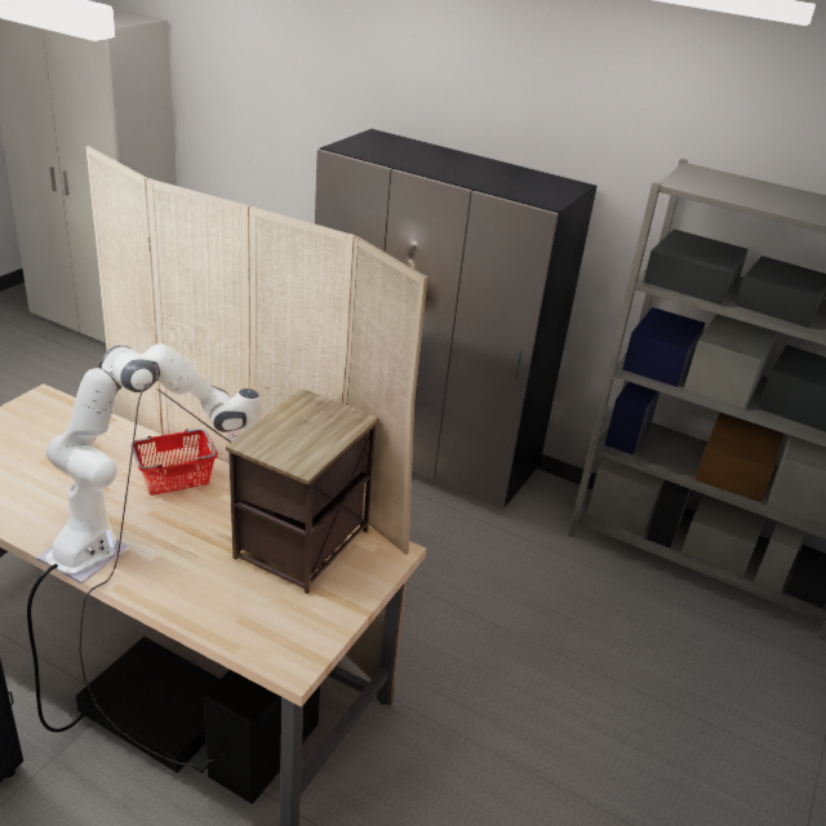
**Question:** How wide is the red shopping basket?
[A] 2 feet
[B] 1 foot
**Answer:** [B] 1 foot

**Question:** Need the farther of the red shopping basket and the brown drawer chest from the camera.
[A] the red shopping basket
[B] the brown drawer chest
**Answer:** [A] the red shopping basket

